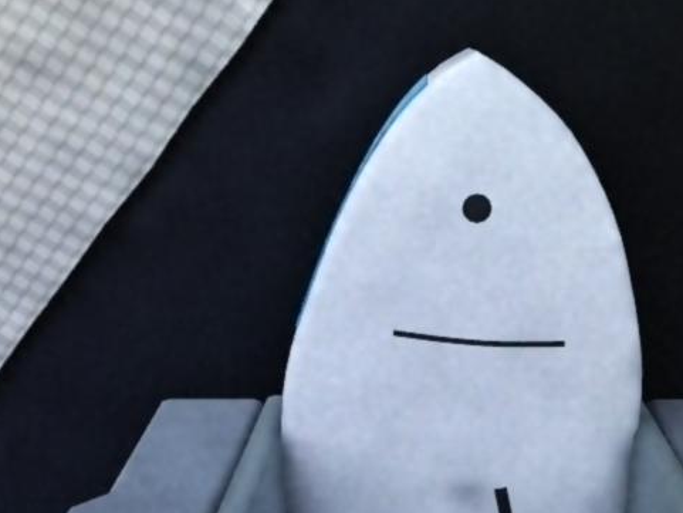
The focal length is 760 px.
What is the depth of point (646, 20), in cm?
8.8
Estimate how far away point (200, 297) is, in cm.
9.8
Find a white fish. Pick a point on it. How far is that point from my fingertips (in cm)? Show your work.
Where the fingertips would meet: at (452, 470), depth ≈ 7.6 cm
White fish: at (460, 219), depth ≈ 6.0 cm
Forward = object depth − fingertip depth = 6.0 − 7.6 = -1.6 cm
Right of the fingertips ≈ 0.0 cm
Down from the fingertips ≈ -2.3 cm
Total distance = √(forward² + right² + down²) = √((-1.6)² + 0.0² + (-2.3)²) = 2.8 cm
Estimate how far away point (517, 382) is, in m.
0.065
